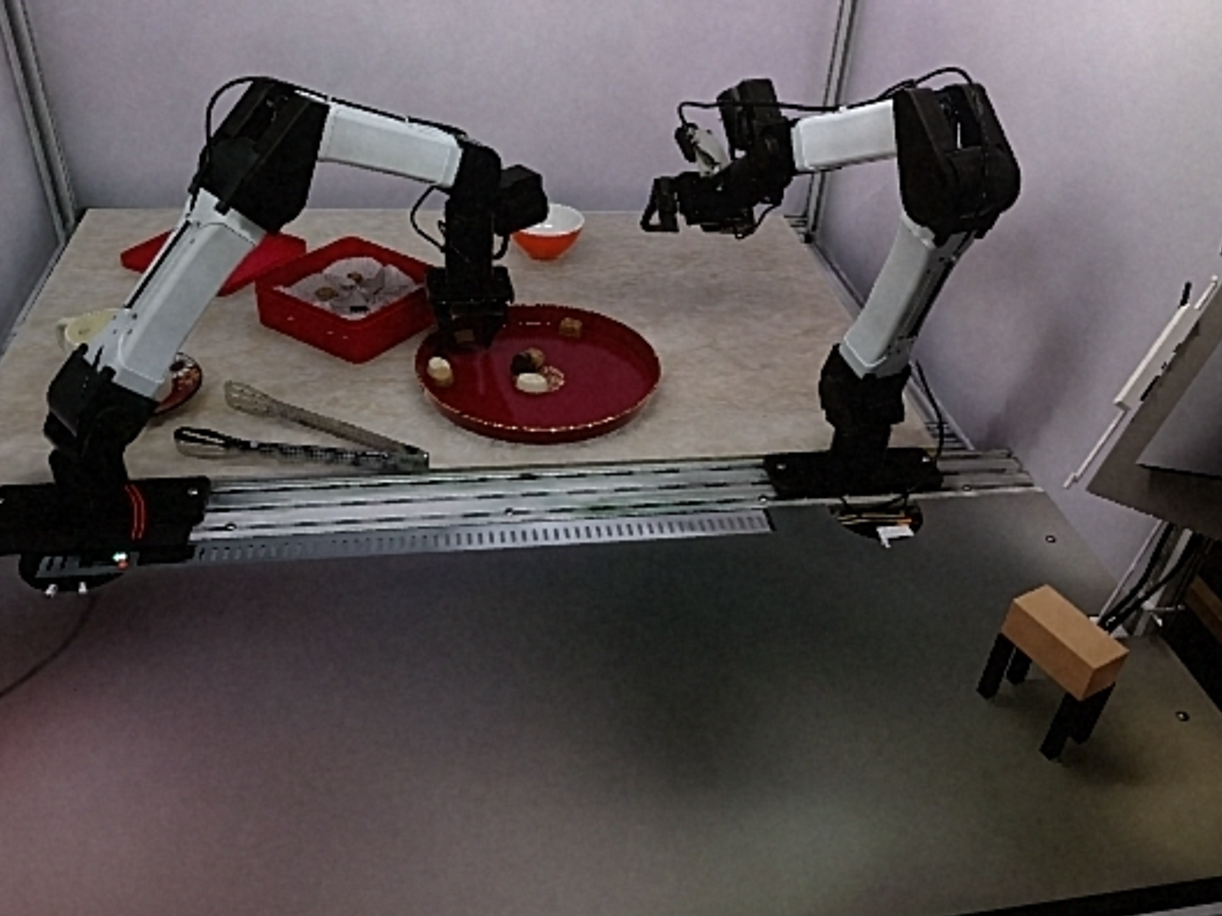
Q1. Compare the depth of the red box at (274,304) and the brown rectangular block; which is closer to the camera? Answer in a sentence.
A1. Checking the red box at (274,304) against the brown rectangular block, the one with less depth is the brown rectangular block.

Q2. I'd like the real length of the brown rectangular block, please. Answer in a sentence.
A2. The longest side of the brown rectangular block is approximately 10.2 centimeters.

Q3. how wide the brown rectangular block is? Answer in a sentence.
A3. From the image, the width of the brown rectangular block is estimated at 5.8 centimeters.

